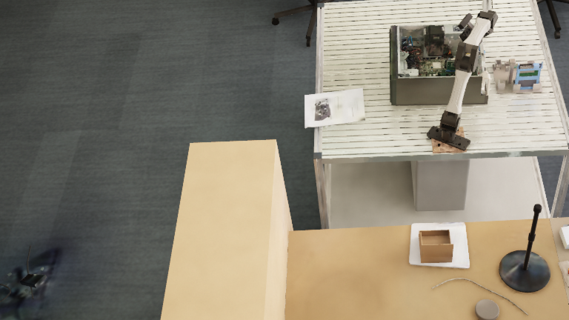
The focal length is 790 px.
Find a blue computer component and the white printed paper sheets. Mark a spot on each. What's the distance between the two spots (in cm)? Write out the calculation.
Blue computer component: at (524, 77), depth ≈ 383.3 cm
White printed paper sheets: at (331, 112), depth ≈ 392.9 cm
Gap across the image ≈ 94.2 cm
Depth gap = 392.9 - 383.3 = 9.6 cm
Total distance = √(gap across the image² + depth gap²) = √(94.2² + 9.6²) = 94.7 cm
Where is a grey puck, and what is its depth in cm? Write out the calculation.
Location: (484, 307)
Edge pixels: (475, 309), (499, 309)
Size in the image = 499 - 475 = 24 px
Real size ≈ 9.4 cm
Depth = focal length × real size / size in the image = 790 × 9.4 / 24 = 309.4 cm
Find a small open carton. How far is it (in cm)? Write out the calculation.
Location: (429, 245)
Edge pixels: (419, 246), (453, 246)
Size in the image = 453 - 419 = 34 px
Real size ≈ 13.8 cm
Depth = focal length × real size / size in the image = 790 × 13.8 / 34 = 320.6 cm
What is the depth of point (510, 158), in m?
4.51
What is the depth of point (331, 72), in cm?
413.2
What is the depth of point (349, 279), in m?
3.36
